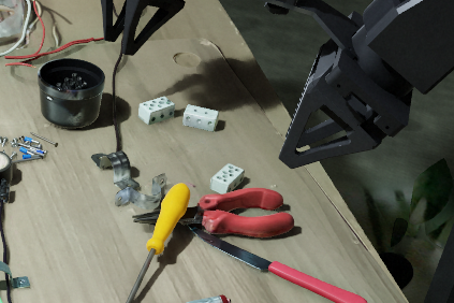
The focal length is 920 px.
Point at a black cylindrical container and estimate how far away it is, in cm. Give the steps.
Pixel: (69, 103)
Endpoints: (39, 92), (101, 92)
Size in pixels = 101 - 39 = 62 px
Real size ≈ 6.7 cm
Distance = focal length × real size / size in pixels = 920 × 6.7 / 62 = 99.4 cm
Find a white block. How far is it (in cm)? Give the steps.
Pixel: (162, 104)
Endpoints: (138, 116), (174, 104)
Size in pixels = √((174 - 138)² + (116 - 104)²) = 38 px
Real size ≈ 4.4 cm
Distance = focal length × real size / size in pixels = 920 × 4.4 / 38 = 106.5 cm
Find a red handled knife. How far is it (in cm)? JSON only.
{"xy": [317, 287], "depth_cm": 85.4}
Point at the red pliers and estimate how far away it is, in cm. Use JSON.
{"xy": [215, 216], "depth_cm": 89.6}
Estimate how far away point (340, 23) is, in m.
0.654
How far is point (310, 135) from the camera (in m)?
0.726
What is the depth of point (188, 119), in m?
1.054
